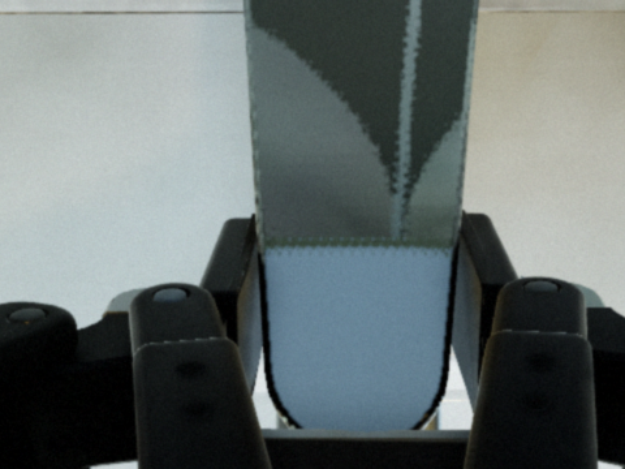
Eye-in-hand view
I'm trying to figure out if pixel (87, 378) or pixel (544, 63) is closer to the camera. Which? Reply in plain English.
In this photo, of pixel (87, 378) and pixel (544, 63), the one closer to the camera is pixel (87, 378).
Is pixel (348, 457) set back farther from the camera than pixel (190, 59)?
no
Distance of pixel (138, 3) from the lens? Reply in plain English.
From where the picture was taken, pixel (138, 3) is about 34.2 cm away.
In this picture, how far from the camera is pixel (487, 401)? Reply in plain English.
From where the picture was taken, pixel (487, 401) is about 9.8 cm away.
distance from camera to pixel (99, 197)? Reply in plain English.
Seen from the camera, pixel (99, 197) lies at a depth of 33.4 cm.
